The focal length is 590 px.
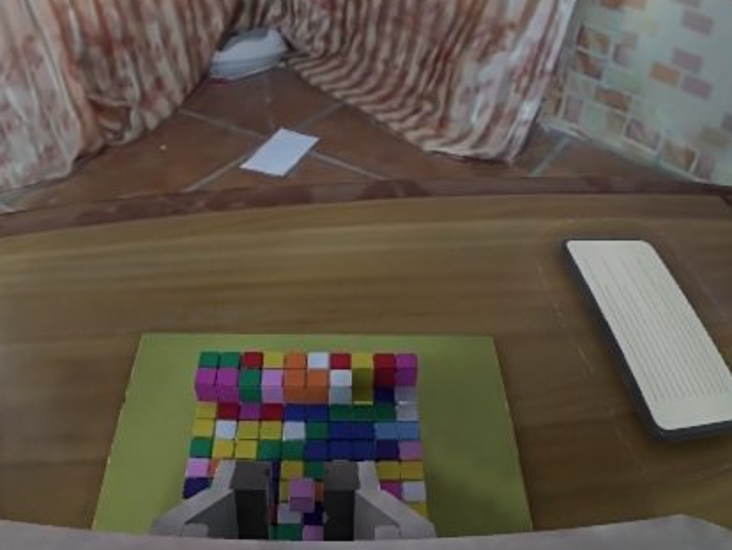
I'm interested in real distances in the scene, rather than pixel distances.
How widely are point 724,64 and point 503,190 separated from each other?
3.925 feet

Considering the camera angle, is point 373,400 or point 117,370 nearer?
point 373,400

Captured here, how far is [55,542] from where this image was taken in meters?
0.098

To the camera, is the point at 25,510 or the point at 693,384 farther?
the point at 693,384

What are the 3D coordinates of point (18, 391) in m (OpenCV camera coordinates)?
(-0.186, 0.060, 0.272)

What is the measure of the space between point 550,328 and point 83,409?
0.853 ft

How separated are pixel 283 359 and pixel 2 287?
9.58 inches

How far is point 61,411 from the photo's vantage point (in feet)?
0.872

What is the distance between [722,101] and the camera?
4.200 ft

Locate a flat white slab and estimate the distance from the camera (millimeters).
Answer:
(663, 338), 314 millimeters

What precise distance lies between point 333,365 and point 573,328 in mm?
181

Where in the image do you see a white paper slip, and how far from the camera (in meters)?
(276, 163), 1.370 meters

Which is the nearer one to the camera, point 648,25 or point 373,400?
point 373,400

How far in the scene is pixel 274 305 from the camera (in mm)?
332

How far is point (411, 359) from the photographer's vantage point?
0.693 ft

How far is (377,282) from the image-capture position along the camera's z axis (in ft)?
1.150

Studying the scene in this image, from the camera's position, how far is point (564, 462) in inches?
10.27

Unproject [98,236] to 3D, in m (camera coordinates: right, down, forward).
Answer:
(-0.184, -0.029, 0.376)

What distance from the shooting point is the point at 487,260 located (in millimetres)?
371
